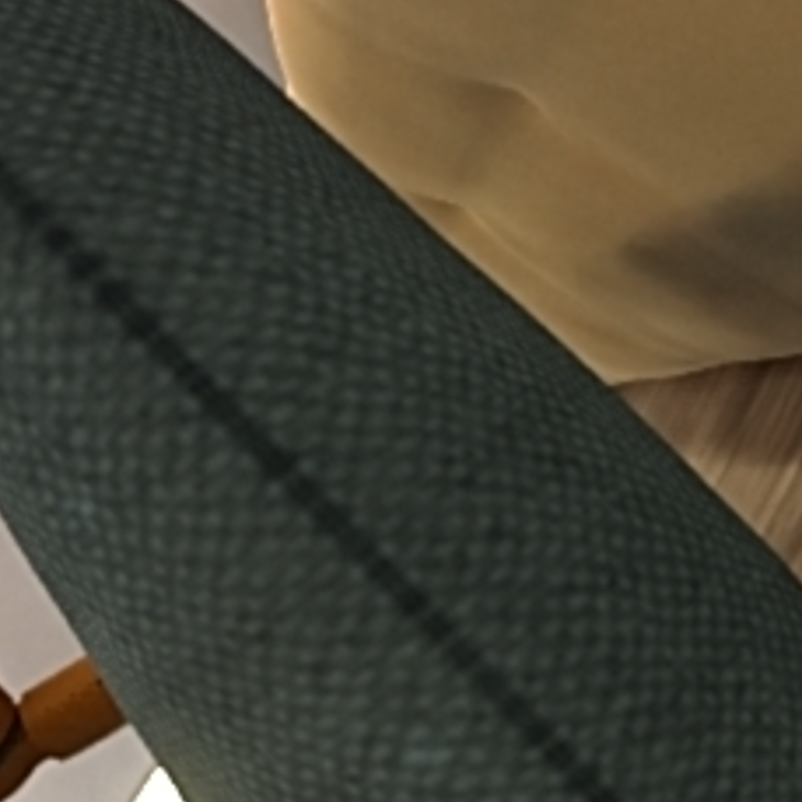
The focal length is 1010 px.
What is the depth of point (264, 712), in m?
0.10
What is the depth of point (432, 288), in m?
0.12
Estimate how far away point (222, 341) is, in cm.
10.1
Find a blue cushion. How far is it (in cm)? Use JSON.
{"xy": [281, 516], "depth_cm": 9.9}
